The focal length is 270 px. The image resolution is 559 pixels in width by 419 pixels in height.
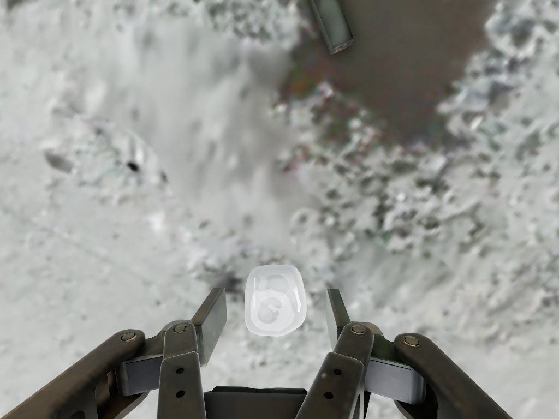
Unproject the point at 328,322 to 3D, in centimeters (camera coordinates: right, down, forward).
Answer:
(2.6, 6.1, 14.4)

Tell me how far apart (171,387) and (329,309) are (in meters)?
0.083

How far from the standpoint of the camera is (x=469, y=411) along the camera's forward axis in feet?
0.230

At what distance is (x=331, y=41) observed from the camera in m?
0.133

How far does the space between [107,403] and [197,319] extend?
42 millimetres

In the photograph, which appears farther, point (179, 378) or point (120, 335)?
point (120, 335)

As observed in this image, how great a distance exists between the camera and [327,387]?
7.3 cm

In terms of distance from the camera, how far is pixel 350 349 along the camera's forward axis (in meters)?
0.094

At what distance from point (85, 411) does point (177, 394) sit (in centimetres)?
3.7

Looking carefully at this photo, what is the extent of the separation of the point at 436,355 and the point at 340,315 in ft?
0.132

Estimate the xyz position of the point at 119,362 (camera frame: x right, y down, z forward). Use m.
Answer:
(-0.058, 0.055, 0.096)

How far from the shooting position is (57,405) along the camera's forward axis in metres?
0.076

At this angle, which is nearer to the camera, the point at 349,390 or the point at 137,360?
the point at 349,390

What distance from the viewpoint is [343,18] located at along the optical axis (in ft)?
0.430

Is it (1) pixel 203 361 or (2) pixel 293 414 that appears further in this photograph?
(1) pixel 203 361

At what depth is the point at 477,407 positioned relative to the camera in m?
0.071

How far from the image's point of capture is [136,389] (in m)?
0.103
